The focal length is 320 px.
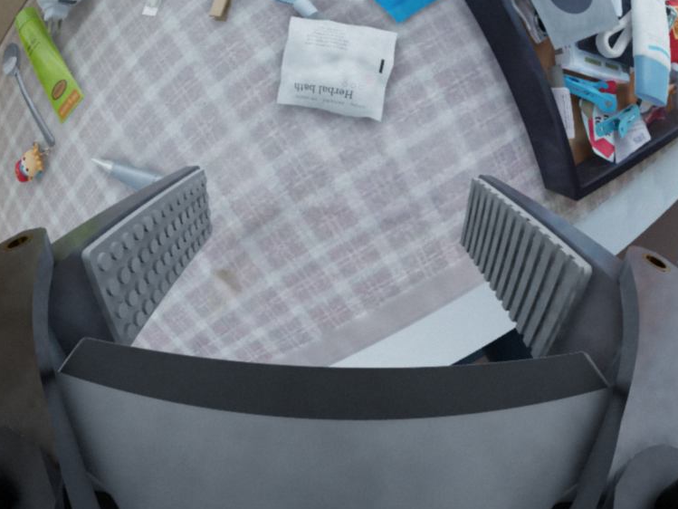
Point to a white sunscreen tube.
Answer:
(638, 50)

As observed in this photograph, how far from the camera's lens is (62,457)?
0.01m

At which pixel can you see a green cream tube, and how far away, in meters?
(65, 93), 0.208 meters

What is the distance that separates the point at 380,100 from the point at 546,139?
0.441 ft

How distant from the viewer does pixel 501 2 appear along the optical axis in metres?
0.15

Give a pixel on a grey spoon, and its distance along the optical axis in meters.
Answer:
[37,116], 0.212 meters

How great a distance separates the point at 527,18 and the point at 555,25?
2.5cm

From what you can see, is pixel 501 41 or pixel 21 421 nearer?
pixel 21 421

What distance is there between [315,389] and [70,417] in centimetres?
2.0

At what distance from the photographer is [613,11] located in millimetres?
123

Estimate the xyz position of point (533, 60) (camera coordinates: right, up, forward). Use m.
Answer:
(0.135, 0.134, 0.167)

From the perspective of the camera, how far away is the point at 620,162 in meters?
0.19

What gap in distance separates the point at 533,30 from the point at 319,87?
170 millimetres

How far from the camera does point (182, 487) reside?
0.01m

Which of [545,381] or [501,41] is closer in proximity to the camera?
[545,381]

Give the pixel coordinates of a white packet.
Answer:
[362,68]

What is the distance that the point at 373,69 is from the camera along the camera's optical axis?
20.2 centimetres

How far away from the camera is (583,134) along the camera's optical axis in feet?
0.74

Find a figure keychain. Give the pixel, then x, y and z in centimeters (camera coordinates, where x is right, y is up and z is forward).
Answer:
[25, 173], at (-32.9, 8.5, 21.8)

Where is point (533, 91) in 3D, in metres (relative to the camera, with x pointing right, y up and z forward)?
(0.144, 0.120, 0.187)

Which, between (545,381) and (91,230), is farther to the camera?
(91,230)

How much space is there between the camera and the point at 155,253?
6.4cm
